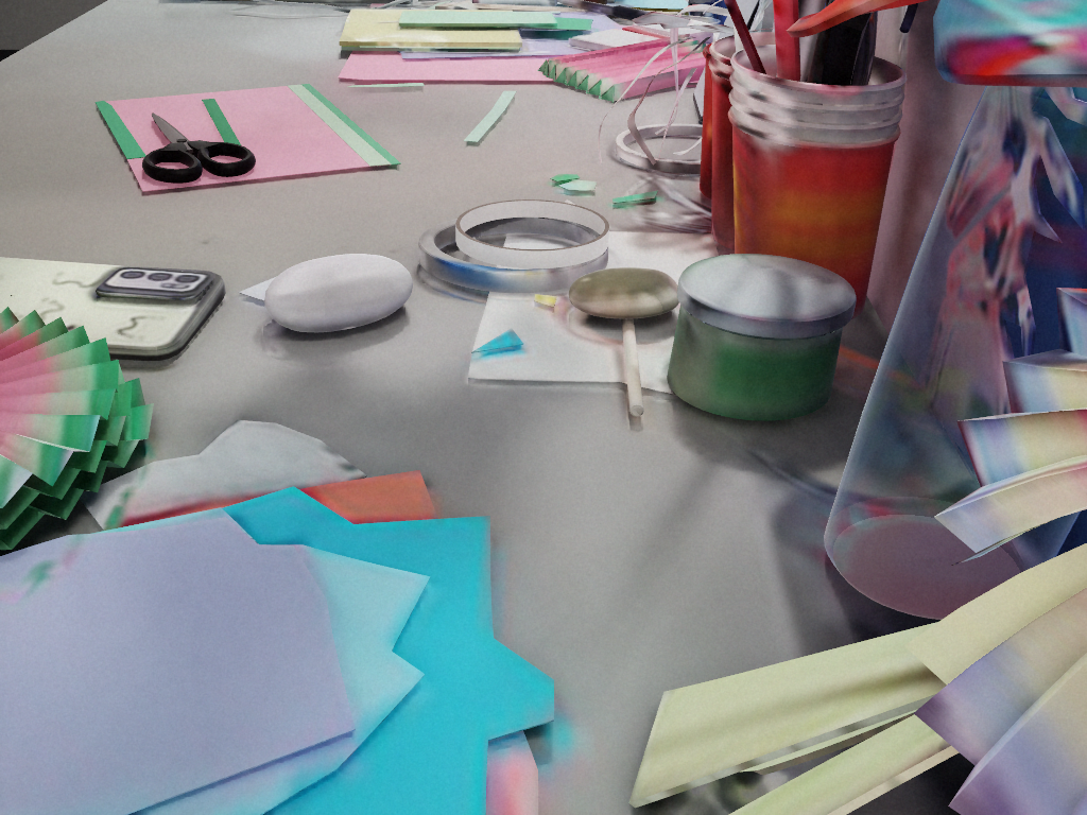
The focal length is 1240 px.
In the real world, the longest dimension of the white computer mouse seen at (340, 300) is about 64 millimetres.
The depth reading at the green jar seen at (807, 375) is 456 millimetres.
